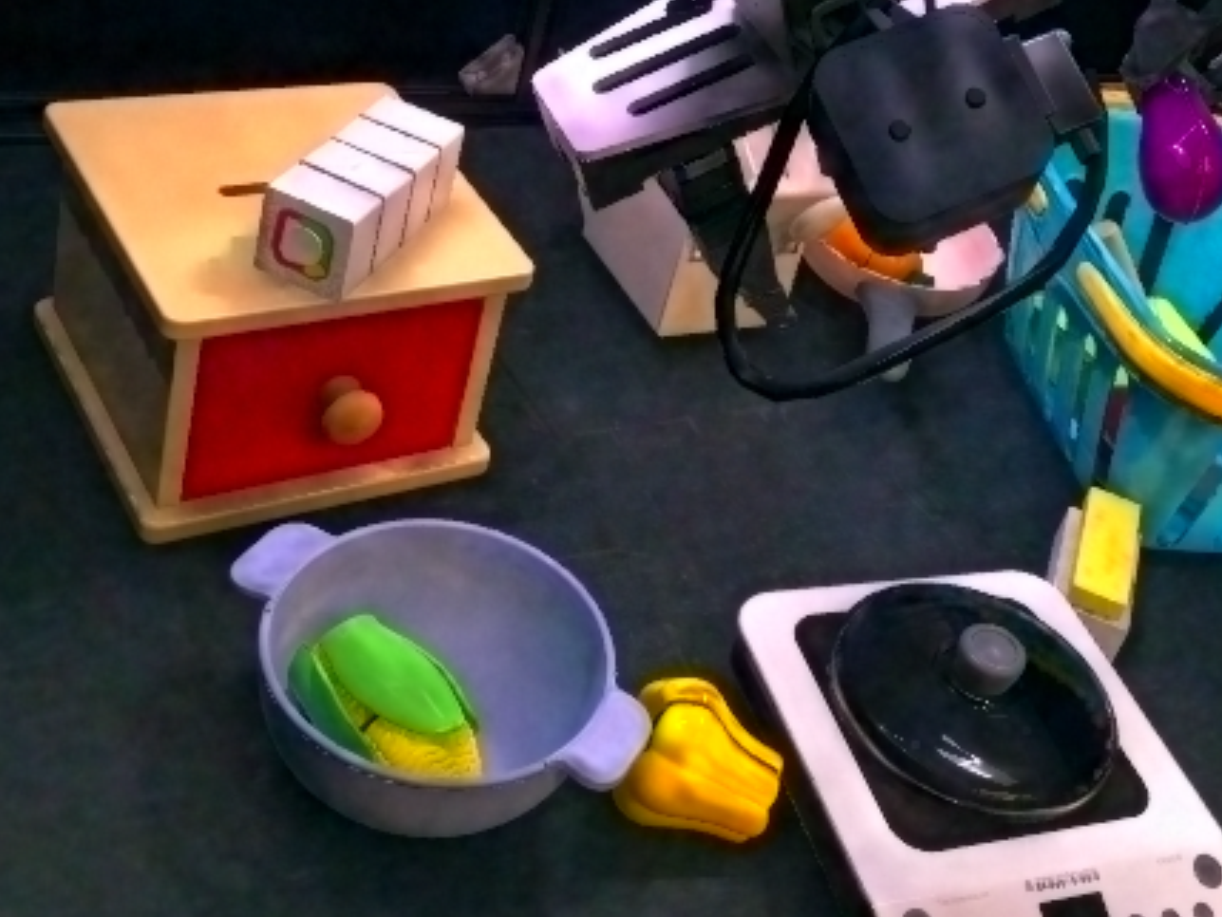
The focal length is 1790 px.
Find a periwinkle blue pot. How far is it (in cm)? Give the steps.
Position in the image: (536, 645)
Edges: (265, 716), (597, 607)
Size in pixels = sqrt((597 - 265)**2 + (716 - 607)**2) = 349 px
Real size ~ 12.3 cm
Depth = focal length * real size / size in pixels = 1790 * 12.3 / 349 = 63.1 cm
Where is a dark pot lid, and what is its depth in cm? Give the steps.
Position in the image: (984, 710)
Edges: (834, 633), (1110, 771)
Size in pixels = sqrt((1110 - 834)**2 + (771 - 633)**2) = 309 px
Real size ~ 11.6 cm
Depth = focal length * real size / size in pixels = 1790 * 11.6 / 309 = 67.2 cm
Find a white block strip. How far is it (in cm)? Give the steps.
Position in the image: (337, 254)
Edges: (262, 209), (372, 256)
Size in pixels = sqrt((372 - 262)**2 + (256 - 209)**2) = 120 px
Real size ~ 4.3 cm
Depth = focal length * real size / size in pixels = 1790 * 4.3 / 120 = 64.1 cm
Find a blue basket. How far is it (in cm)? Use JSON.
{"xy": [1160, 411], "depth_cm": 79.7}
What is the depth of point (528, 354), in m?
0.854
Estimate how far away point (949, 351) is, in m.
0.959
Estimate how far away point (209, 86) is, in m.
0.946
